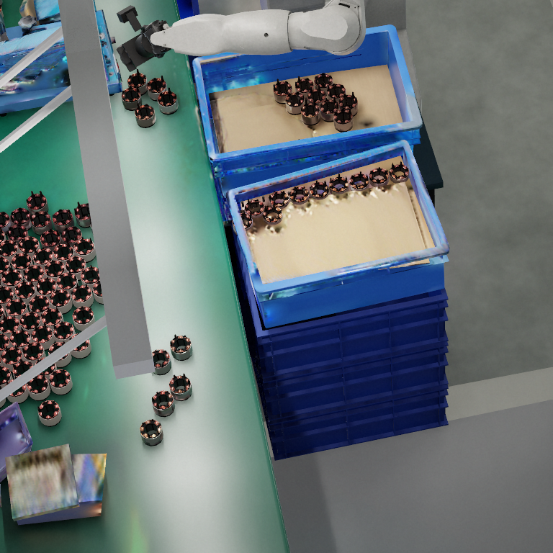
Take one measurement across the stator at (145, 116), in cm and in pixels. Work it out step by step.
Real size ≈ 5.8 cm
Edges: (145, 105), (145, 127)
Size in pixels = 127 − 105 = 22 px
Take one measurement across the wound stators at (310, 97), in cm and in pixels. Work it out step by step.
Real size ≈ 22.8 cm
Edges: (272, 90), (358, 107)
Size in pixels = √((358 − 272)² + (107 − 90)²) = 88 px
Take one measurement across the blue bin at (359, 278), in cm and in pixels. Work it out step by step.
Real size ≈ 47.0 cm
Edges: (245, 265), (435, 210)
Size in pixels = √((435 − 245)² + (265 − 210)²) = 198 px
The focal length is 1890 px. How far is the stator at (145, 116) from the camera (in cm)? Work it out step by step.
Depth = focal length × real size / size in pixels = 1890 × 5.8 / 22 = 498.3 cm
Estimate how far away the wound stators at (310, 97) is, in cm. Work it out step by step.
Depth = focal length × real size / size in pixels = 1890 × 22.8 / 88 = 489.7 cm
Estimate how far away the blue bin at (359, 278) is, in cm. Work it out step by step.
Depth = focal length × real size / size in pixels = 1890 × 47.0 / 198 = 448.6 cm
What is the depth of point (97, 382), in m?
4.27
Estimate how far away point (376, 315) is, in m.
4.57
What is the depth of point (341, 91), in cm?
483.6
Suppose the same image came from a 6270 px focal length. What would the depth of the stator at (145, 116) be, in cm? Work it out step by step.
Depth = focal length × real size / size in pixels = 6270 × 5.8 / 22 = 1653.0 cm
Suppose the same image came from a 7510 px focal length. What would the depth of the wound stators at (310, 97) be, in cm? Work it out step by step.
Depth = focal length × real size / size in pixels = 7510 × 22.8 / 88 = 1945.8 cm
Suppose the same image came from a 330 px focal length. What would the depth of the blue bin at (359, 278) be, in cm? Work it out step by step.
Depth = focal length × real size / size in pixels = 330 × 47.0 / 198 = 78.3 cm
